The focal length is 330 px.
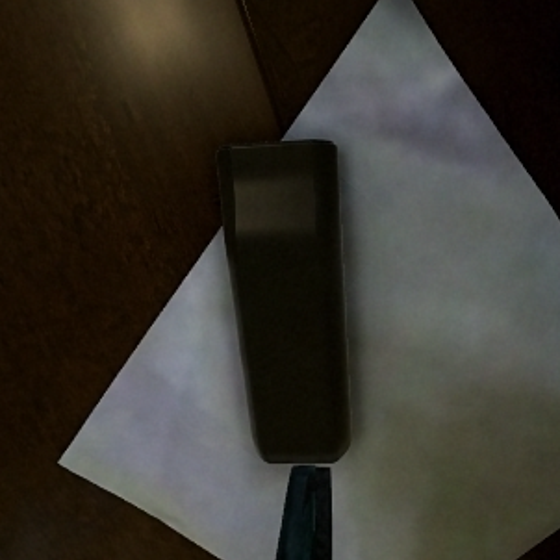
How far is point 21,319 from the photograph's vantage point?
20.5 cm

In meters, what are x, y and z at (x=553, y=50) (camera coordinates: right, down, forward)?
(0.124, -0.104, 0.117)

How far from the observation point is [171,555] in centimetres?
25.0

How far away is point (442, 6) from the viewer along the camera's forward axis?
0.392ft

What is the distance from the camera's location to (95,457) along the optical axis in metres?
0.227

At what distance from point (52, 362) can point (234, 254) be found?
0.443 ft

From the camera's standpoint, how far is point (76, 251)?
185 millimetres

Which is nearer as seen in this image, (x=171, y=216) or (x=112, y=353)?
(x=171, y=216)

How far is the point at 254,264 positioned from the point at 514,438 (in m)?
0.182

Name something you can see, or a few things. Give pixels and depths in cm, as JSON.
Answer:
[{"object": "dark elongated block", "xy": [267, 236], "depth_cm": 13.7}]

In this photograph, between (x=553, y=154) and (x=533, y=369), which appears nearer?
(x=553, y=154)

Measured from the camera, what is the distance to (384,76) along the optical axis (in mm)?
130

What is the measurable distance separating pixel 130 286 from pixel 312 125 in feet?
0.408

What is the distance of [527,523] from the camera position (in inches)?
7.78

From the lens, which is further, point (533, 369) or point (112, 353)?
point (112, 353)

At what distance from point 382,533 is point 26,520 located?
0.741ft

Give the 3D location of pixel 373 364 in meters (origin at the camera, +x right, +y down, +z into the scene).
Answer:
(0.054, 0.043, 0.177)

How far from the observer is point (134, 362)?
20.0 centimetres
